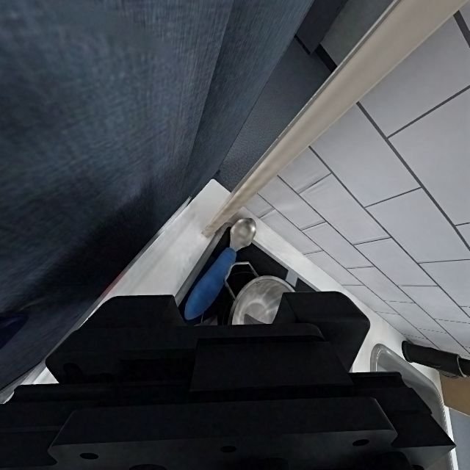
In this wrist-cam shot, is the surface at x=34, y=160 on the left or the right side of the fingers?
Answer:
left
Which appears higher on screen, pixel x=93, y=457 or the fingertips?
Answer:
the fingertips
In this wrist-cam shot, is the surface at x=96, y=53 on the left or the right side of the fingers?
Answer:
left
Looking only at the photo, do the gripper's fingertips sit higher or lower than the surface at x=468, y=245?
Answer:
lower
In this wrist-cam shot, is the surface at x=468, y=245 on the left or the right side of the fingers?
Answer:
right
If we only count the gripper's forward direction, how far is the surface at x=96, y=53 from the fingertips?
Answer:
2.1 cm
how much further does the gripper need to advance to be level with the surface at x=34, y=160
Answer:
0.7 cm
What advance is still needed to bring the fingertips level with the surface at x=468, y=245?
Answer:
0.9 cm
